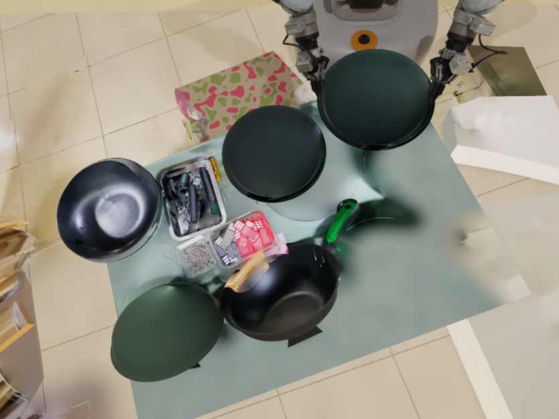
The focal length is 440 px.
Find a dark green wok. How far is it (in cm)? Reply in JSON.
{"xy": [384, 92], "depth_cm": 135.9}
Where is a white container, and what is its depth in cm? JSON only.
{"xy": [510, 123], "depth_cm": 154.7}
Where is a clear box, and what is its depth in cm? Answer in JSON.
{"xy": [189, 243], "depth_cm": 138.9}
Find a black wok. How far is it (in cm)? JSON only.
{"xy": [296, 301], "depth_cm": 124.2}
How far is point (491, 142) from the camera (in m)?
1.53
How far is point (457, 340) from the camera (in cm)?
140.2
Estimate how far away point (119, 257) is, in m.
1.29
